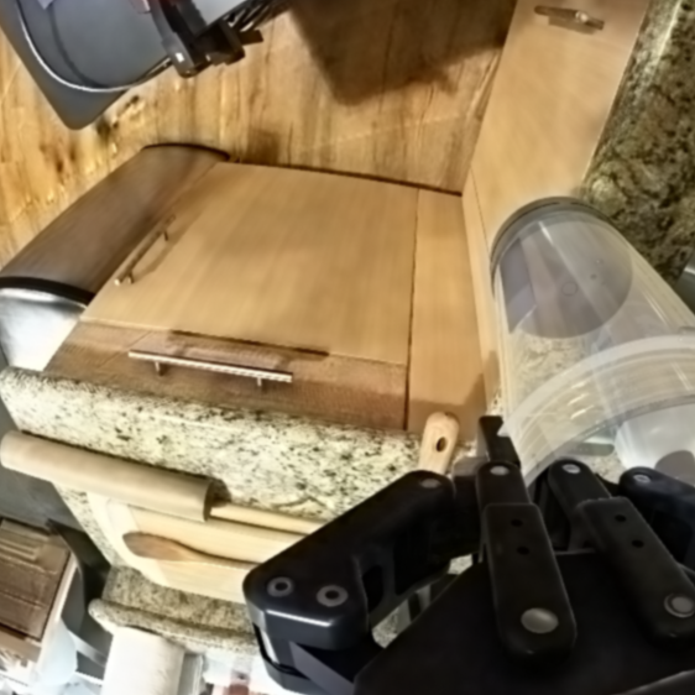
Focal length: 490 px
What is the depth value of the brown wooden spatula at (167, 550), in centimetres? 61.8 centimetres.
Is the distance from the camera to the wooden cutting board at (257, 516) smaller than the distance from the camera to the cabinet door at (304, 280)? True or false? True.
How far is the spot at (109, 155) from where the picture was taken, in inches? 46.5 inches.
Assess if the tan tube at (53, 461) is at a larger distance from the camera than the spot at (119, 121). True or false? False.
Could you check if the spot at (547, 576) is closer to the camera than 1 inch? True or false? False.
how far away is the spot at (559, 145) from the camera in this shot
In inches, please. 17.4 inches.
